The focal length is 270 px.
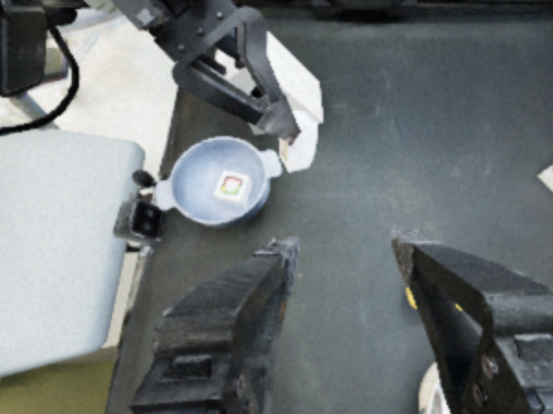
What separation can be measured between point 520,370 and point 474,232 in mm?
353

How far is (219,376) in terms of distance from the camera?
67 mm

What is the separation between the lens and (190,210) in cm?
39.6

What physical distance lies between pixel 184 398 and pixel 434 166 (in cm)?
40.8

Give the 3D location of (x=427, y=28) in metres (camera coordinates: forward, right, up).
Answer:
(0.444, 0.287, 0.327)

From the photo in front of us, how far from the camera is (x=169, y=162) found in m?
0.457

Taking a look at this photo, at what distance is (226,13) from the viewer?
139 millimetres

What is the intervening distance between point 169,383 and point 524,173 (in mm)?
479

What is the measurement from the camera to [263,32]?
0.147 metres

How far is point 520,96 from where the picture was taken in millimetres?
363

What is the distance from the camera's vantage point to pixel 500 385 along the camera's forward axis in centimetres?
5.2

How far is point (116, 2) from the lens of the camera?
0.113 meters

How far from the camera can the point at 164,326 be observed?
2.96 inches

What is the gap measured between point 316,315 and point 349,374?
7.6 centimetres

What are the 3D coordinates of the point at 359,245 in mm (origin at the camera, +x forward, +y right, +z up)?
(351, 123, -52)

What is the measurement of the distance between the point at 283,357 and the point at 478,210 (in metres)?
0.323

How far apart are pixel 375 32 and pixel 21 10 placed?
481mm

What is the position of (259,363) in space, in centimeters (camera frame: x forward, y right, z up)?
(9.9, -0.2, -5.4)
